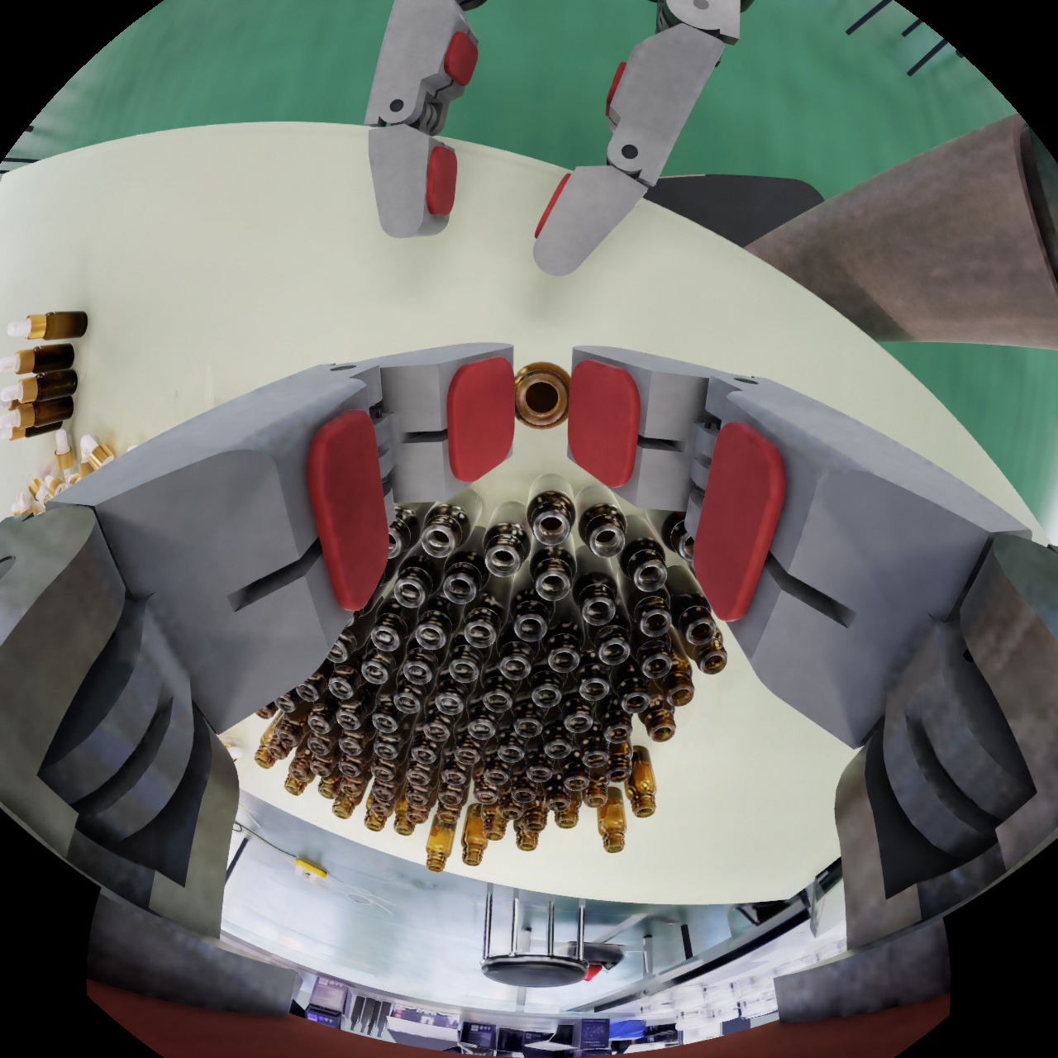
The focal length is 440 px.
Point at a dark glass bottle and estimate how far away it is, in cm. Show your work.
Position in the image: (643, 563)
Edge pixels: (619, 563), (660, 543)
Span in the image = sqrt((660 - 619)^2 + (563 - 543)^2) = 46 px
Actual span ≈ 2.2 cm
Distance from the camera = focal length * actual span / span in the image = 440 * 2.2 / 46 = 21.0 cm
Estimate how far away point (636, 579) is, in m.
0.19
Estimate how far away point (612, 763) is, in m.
0.24
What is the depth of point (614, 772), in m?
0.25
